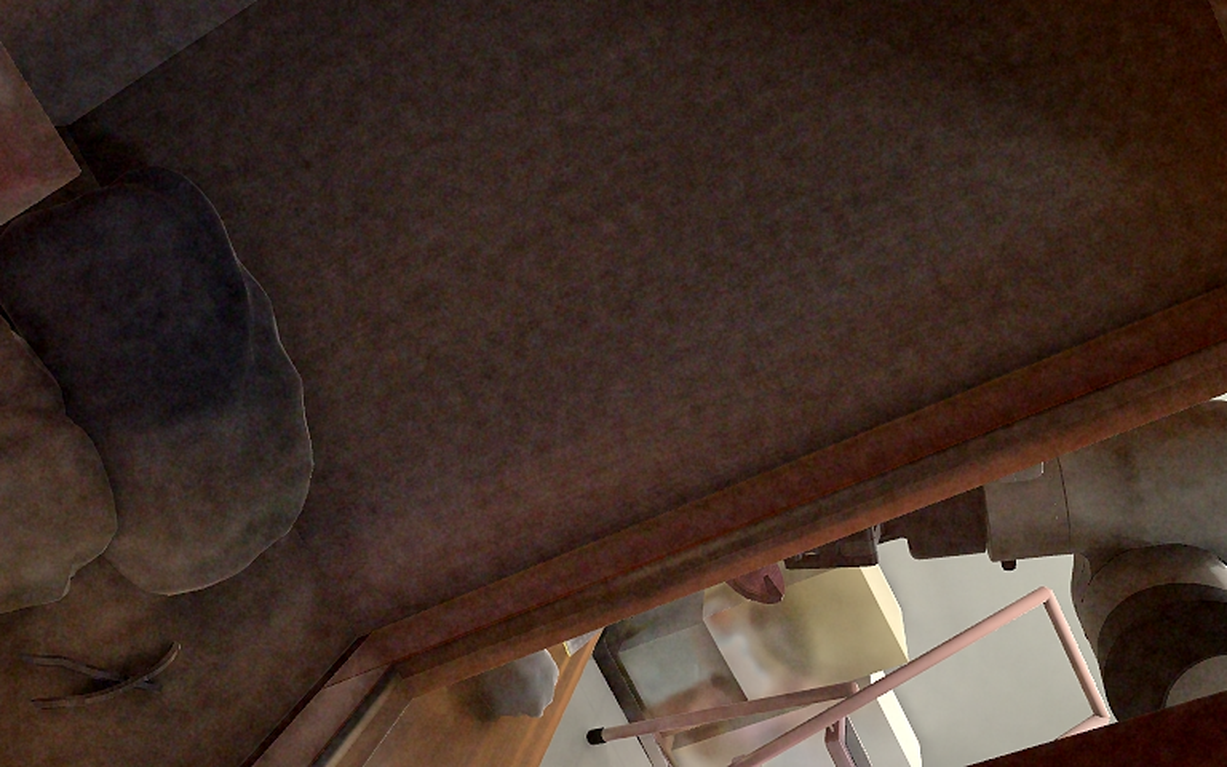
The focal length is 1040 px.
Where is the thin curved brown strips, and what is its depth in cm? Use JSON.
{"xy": [114, 675], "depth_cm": 37.9}
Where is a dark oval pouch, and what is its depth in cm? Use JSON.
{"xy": [222, 478], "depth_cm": 40.6}
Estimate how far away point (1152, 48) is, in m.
0.382
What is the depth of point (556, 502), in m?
0.481
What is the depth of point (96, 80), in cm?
44.7
